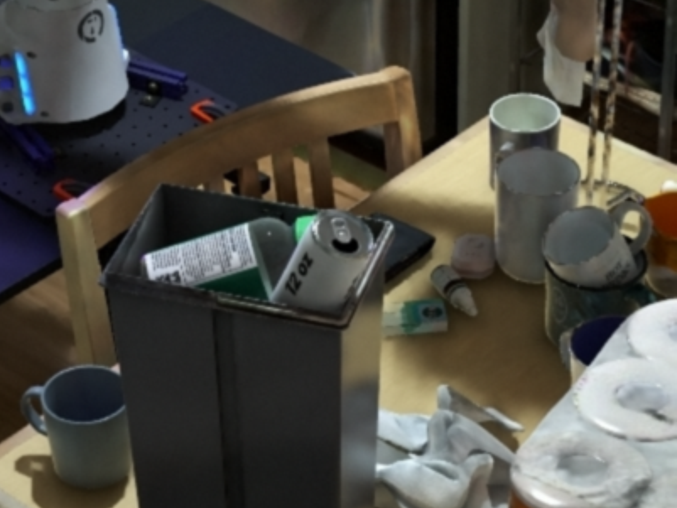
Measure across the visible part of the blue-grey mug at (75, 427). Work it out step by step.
Real span ≈ 11.6 cm
Opposite edges: (67, 369), (84, 487)
Apparent span = sqrt((84 - 67)^2 + (487 - 369)^2) = 119 px
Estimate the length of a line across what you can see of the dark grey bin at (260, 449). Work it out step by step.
Real span ≈ 23.4 cm
Opposite edges: (121, 388), (378, 406)
Apparent span = sqrt((378 - 121)^2 + (406 - 388)^2) = 258 px
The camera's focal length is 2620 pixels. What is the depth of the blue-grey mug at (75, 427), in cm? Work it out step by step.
Depth = focal length * real span / apparent span = 2620 * 11.6 / 119 = 255.4 cm
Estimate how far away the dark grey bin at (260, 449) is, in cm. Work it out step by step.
Depth = focal length * real span / apparent span = 2620 * 23.4 / 258 = 237.6 cm
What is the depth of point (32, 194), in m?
2.940
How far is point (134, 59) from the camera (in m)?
3.111
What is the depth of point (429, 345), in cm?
270.7
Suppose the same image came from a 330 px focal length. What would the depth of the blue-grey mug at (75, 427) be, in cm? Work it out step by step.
Depth = focal length * real span / apparent span = 330 * 11.6 / 119 = 32.2 cm
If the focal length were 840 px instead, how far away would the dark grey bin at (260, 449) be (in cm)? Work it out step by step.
Depth = focal length * real span / apparent span = 840 * 23.4 / 258 = 76.2 cm
